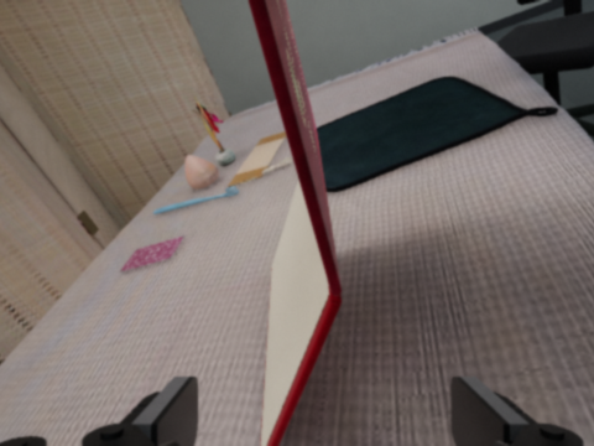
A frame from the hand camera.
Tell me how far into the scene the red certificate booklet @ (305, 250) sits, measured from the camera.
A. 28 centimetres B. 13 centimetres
A
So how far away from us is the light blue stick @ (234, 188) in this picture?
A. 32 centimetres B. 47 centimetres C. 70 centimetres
C
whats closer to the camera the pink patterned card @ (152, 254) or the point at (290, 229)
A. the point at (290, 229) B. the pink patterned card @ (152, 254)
A
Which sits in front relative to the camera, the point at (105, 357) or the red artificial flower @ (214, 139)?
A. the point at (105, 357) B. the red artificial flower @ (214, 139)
A
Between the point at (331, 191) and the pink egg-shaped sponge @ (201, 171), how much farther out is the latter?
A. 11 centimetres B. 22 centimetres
B
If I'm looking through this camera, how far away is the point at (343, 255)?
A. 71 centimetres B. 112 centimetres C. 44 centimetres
C
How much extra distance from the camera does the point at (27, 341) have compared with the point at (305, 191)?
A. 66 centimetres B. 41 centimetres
B
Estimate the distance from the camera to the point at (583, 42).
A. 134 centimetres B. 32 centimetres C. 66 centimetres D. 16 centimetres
A
